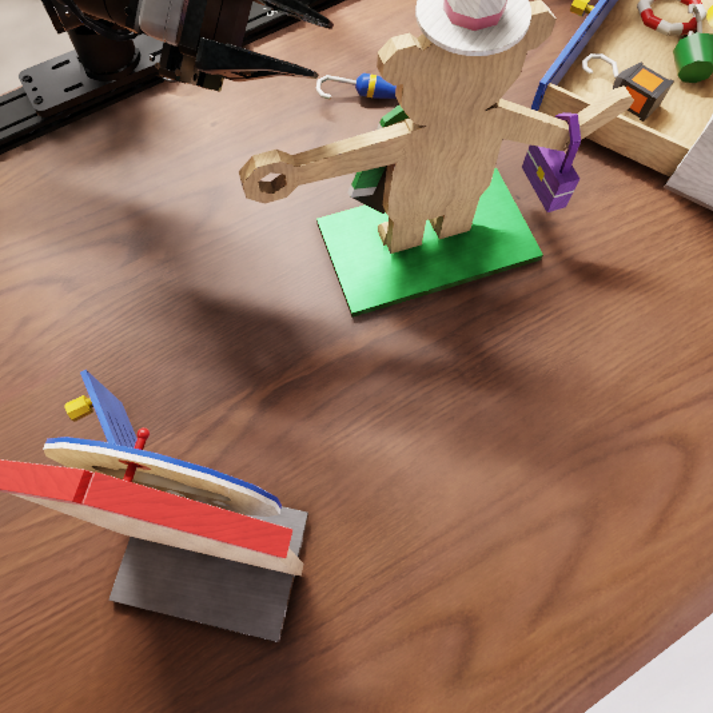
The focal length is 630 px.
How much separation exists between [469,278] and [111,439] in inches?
14.09

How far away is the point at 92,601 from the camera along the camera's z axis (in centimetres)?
51.6

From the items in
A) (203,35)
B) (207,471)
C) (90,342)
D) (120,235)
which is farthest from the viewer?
(120,235)

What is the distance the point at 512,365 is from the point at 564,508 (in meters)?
0.13

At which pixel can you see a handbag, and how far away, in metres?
(550, 178), 0.580 metres

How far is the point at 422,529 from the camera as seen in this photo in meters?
0.54

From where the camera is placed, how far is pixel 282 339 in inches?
23.76

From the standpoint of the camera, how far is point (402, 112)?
48.0 centimetres

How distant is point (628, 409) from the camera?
22.81 inches

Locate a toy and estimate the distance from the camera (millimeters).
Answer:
[253,578], 513 millimeters

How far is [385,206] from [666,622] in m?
0.41

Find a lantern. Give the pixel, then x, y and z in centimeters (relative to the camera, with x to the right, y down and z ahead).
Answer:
[653,84], at (31.3, -28.7, 66.6)

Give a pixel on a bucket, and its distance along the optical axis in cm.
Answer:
(690, 64), 68.5 cm

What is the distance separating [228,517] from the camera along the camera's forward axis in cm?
29.9

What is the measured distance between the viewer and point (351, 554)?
0.53 metres

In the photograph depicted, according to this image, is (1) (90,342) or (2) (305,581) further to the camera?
(1) (90,342)

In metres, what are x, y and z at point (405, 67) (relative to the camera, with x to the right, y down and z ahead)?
(0.032, -0.190, 0.409)

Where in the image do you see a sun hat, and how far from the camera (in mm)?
(484, 12), 374 mm

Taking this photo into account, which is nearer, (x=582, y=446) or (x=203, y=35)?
(x=203, y=35)

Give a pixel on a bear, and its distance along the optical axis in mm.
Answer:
(478, 222), 642 mm

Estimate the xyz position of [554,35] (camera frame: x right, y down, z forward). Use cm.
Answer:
(23.9, -38.7, 75.5)

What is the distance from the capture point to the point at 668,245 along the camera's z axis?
0.65 meters

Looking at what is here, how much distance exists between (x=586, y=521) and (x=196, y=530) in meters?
0.37
